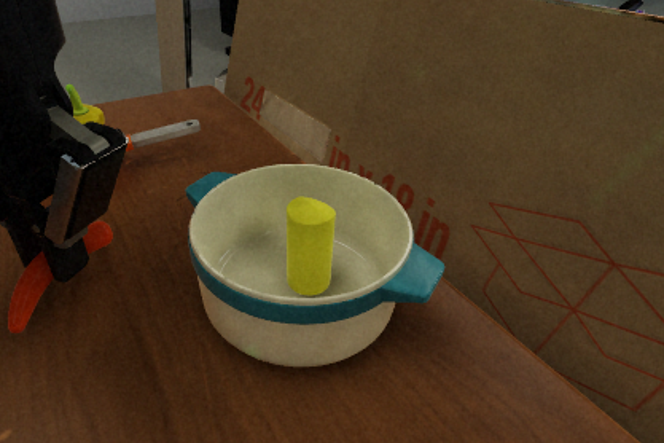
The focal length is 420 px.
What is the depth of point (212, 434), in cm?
19.4
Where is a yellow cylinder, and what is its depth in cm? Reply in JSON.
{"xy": [304, 247], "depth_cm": 23.5}
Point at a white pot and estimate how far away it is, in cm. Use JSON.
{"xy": [370, 244], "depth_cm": 28.1}
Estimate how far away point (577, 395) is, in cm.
21.0
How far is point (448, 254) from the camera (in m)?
0.31
